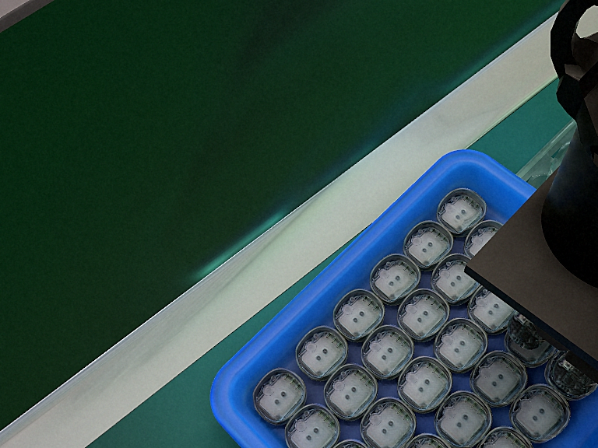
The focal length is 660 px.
**Question:** Which one is more in the foreground, the spot at pixel (285, 327) or the spot at pixel (289, 146)?
**Answer:** spot at pixel (285, 327)

**Question:** Compared with the spot at pixel (223, 109), is the housing near (525, 416) closer to the camera? (yes/no)
**Answer:** Yes

**Question:** How far away from the viewer does the spot at pixel (583, 259) sit in millimetres? Digits only.
**Answer:** 228

**Question:** What's the distance from my viewpoint to the spot at pixel (392, 333) in millimetres? Digits only.
**Answer:** 364

**Question:** Find the distance between the spot at pixel (97, 409) and the camera. (Unit: millimetres) Digits only.
**Answer:** 395

**Question:** How far is the spot at pixel (33, 216) from where the picture was taken in millimetres? Digits only.
**Answer:** 476

**Question:** What is the Euclidean distance between the spot at pixel (285, 327) and the housing near (525, 416) in millimetres? Digits only.
**Answer:** 133

